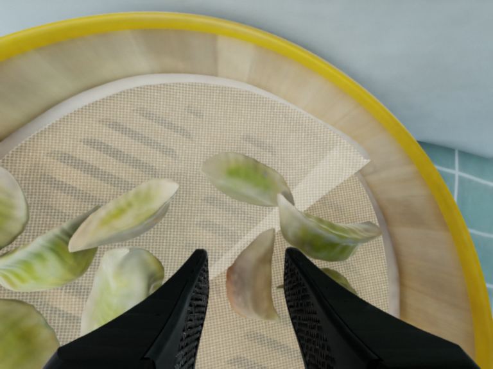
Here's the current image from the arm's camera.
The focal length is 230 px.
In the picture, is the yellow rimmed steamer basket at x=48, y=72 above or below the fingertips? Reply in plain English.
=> The yellow rimmed steamer basket at x=48, y=72 appears above the fingertips in the picture.
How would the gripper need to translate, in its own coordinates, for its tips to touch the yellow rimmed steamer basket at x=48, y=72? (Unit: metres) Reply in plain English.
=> The move that takes the tool tip to the yellow rimmed steamer basket at x=48, y=72, in its own frame, is 0.086 m to the left, 0.089 m up and 0.017 m forward.
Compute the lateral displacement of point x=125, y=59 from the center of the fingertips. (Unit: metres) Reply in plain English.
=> The arm's lateral step to align the jaws with point x=125, y=59 is 0.056 m to the left.
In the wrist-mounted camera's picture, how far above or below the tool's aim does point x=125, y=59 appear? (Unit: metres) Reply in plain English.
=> The up/down offset of point x=125, y=59 from the tool axis, in the gripper's own frame, is 0.096 m up.
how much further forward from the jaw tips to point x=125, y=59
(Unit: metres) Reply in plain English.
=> The forward offset of point x=125, y=59 from the gripper's fingertips along the tool axis is 0.028 m.
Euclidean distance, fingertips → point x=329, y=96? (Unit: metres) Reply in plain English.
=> The Euclidean distance from the gripper fingertips to point x=329, y=96 is 0.090 m.
